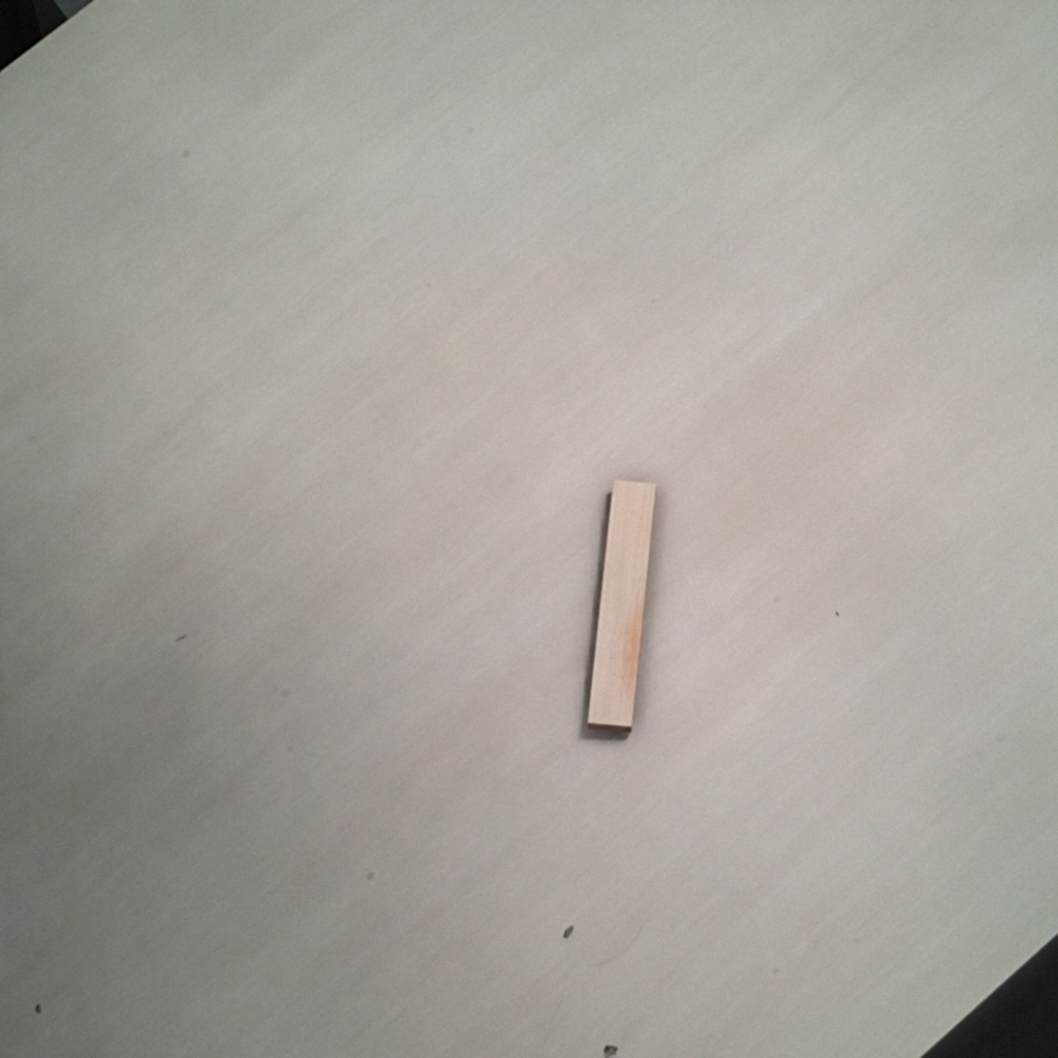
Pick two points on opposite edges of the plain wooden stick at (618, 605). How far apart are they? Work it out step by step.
Actual size ≈ 1.7 cm
Opposite edges: (600, 604), (643, 608)
Apparent size = sqrt((643 - 600)^2 + (608 - 604)^2) = 43 px
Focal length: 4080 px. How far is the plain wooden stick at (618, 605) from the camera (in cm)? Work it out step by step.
Depth = focal length * actual size / apparent size = 4080 * 1.7 / 43 = 161.3 cm
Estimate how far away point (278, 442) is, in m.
1.683
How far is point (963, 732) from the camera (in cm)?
162.5
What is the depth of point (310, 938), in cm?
159.9
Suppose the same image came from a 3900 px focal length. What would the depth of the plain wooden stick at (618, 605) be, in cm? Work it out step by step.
Depth = focal length * actual size / apparent size = 3900 * 1.7 / 43 = 154.2 cm
